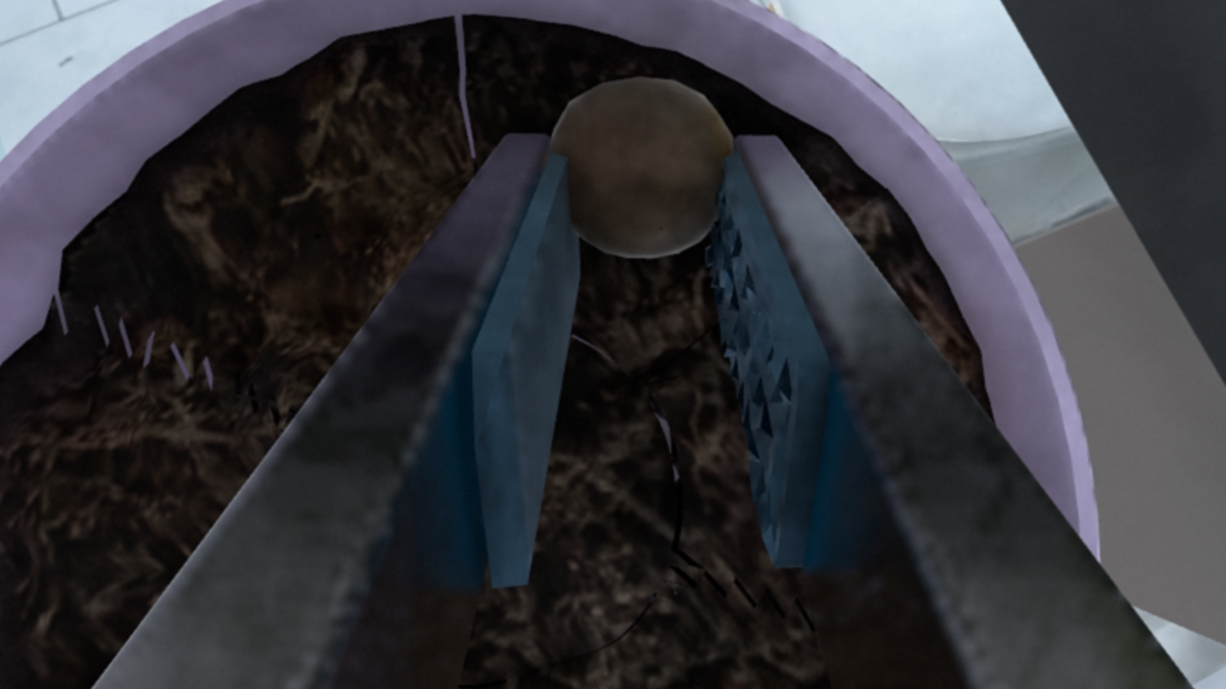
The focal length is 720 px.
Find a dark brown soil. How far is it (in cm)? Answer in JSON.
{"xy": [284, 221], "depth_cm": 11.2}
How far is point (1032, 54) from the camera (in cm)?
17.7
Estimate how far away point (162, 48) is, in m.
0.096
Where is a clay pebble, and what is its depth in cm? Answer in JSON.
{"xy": [650, 139], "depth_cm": 7.9}
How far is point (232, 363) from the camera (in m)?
0.109
